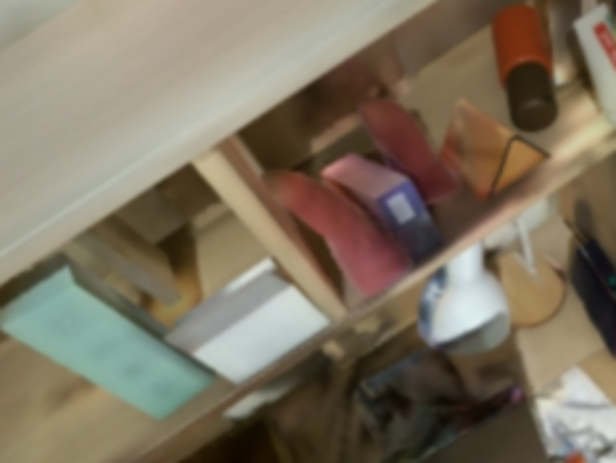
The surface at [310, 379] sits 42 inches from the camera.
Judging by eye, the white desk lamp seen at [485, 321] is 28 inches from the camera.
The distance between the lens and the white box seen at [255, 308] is 20 inches.
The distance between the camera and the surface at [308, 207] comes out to 17 inches.
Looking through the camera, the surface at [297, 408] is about 42 inches away.
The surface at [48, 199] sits 14 inches from the camera.
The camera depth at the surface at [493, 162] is 21 inches.
